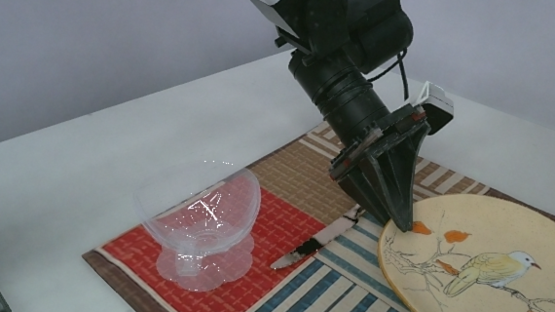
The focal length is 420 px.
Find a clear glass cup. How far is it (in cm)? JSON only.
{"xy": [201, 202], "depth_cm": 41.8}
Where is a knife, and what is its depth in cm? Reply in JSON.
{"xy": [291, 256], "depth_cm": 41.2}
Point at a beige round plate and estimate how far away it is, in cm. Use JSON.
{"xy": [493, 302], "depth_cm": 35.2}
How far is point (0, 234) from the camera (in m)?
0.435
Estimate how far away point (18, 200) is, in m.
0.478
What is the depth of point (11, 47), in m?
0.592
